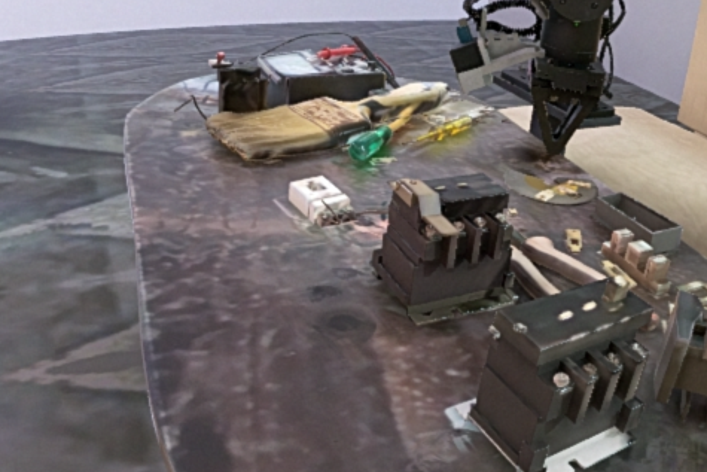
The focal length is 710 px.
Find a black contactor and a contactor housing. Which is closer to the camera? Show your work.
Black contactor: pixel (570, 374), depth ≈ 33.9 cm
Contactor housing: pixel (691, 356), depth ≈ 39.2 cm
Comparison: 33.9 < 39.2
Closer to the camera: black contactor
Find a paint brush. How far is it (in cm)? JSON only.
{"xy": [261, 134], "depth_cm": 71.4}
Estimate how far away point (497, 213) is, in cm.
50.3
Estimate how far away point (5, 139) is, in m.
1.961
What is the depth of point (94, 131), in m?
2.080
